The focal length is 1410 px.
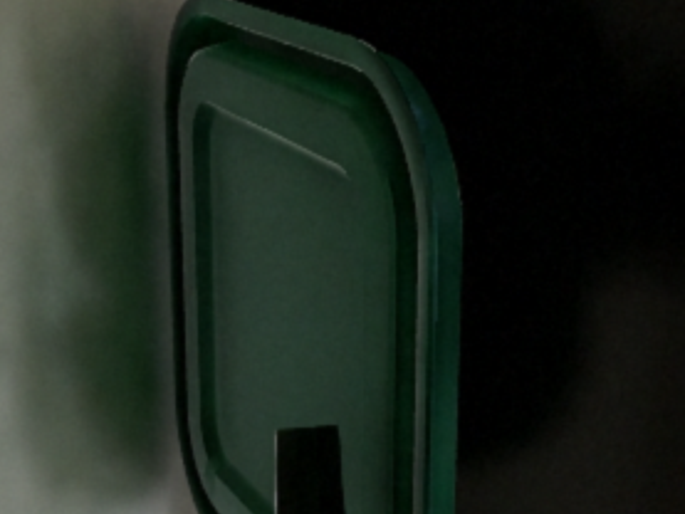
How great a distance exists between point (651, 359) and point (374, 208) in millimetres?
65

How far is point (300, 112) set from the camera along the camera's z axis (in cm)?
17.8

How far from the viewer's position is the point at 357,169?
16.5cm

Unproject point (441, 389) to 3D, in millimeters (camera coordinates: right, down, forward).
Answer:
(11, 15, 160)

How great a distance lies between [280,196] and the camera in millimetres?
192

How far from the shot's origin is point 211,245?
0.721ft

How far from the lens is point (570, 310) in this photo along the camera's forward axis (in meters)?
0.209

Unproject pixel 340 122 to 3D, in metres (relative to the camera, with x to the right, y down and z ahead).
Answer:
(0.000, -0.016, 0.168)

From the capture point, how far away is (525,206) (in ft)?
0.679

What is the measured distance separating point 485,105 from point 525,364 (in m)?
0.040

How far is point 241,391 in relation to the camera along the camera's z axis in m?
0.216

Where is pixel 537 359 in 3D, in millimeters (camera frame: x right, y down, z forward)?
(29, 15, 212)

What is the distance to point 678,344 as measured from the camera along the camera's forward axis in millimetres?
205

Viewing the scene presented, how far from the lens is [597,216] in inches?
8.03
